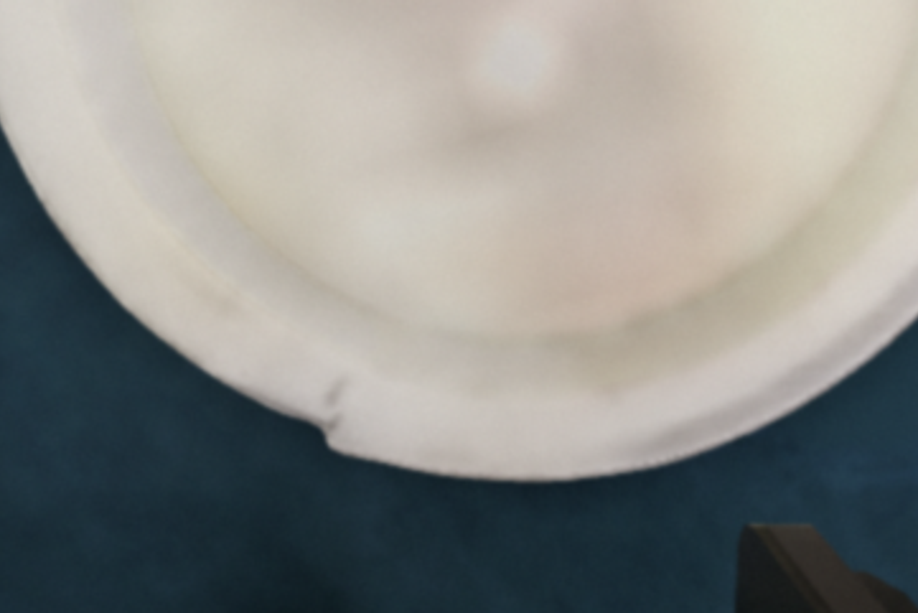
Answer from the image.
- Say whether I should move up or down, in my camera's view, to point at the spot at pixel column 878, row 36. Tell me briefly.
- Up.
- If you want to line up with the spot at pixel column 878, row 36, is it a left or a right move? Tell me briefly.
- Should be right.
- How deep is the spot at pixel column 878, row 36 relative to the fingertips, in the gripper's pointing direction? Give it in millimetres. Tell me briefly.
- 103mm along the approach axis.
